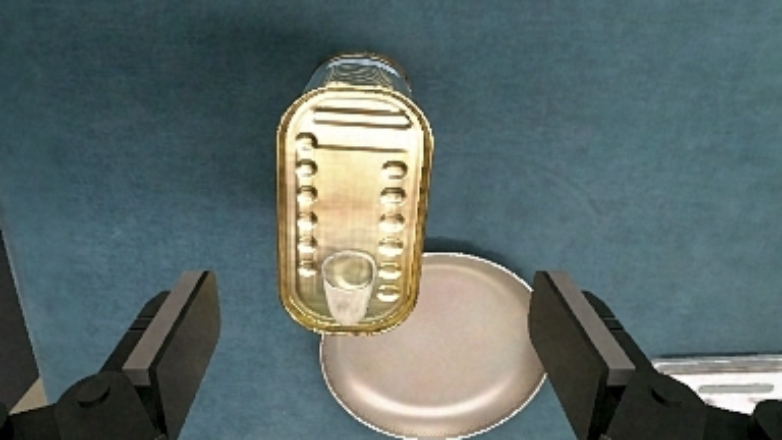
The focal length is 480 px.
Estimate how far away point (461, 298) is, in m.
0.285
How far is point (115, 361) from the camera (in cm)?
9.8
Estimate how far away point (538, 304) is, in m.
0.124
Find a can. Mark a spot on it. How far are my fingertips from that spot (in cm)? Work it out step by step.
Where the fingertips would meet: pixel (374, 287), depth ≈ 13.5 cm
Can: pixel (355, 247), depth ≈ 17.8 cm
Ahead = object depth - fingertip depth = 17.8 - 13.5 = 4.3 cm
Right of the fingertips ≈ -0.6 cm
Down from the fingertips ≈ -0.3 cm
Distance = √(ahead² + right² + down²) = √(4.3² + (-0.6)² + (-0.3)²) = 4.4 cm
